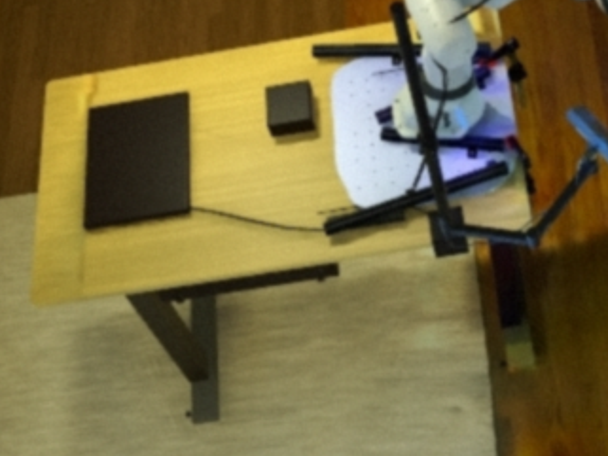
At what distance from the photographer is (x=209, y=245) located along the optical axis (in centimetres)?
295.9

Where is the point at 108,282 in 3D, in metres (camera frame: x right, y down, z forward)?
(-0.467, 0.133, 2.965)

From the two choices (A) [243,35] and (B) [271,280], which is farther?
(A) [243,35]

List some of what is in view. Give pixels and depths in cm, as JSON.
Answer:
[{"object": "flat black panel", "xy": [129, 171], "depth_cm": 310.1}]

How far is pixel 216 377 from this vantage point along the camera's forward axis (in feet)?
12.338

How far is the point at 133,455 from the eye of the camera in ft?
12.280

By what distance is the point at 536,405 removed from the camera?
3519 millimetres

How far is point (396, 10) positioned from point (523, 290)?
5.232ft

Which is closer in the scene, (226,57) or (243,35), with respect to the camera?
(226,57)

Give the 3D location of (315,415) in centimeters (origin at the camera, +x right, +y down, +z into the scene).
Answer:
(3.4, 56.5, 366.3)

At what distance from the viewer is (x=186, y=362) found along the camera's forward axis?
143.21 inches

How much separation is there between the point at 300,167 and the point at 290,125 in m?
0.109

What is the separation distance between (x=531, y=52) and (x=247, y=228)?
1.634m

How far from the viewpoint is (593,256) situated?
12.204ft

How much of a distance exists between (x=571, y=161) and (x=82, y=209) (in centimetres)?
164.3

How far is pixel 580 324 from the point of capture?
142.35 inches

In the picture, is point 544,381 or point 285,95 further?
point 544,381

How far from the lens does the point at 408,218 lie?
2.876 meters
